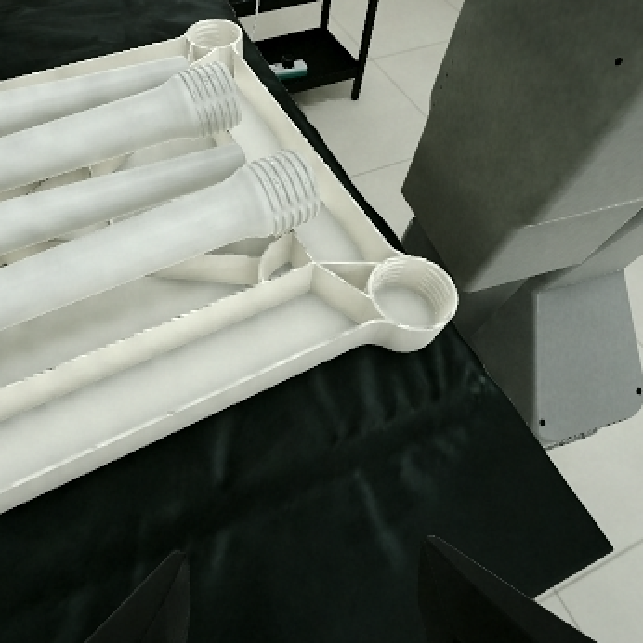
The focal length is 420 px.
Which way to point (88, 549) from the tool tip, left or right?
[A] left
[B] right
A
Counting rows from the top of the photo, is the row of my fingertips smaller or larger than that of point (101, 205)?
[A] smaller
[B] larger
B
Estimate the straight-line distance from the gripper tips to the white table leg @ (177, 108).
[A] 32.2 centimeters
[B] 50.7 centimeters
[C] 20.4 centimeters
A
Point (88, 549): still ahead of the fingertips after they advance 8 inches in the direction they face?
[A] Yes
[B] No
B
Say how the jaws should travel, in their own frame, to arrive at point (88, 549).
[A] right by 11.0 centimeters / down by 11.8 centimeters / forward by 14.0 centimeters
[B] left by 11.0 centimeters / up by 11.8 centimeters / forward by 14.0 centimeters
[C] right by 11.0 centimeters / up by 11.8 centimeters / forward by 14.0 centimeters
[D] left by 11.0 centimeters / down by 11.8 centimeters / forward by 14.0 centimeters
D
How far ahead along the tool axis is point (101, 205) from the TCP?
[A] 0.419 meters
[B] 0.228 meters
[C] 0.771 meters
B
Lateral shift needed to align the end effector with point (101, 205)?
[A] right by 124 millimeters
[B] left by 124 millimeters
B
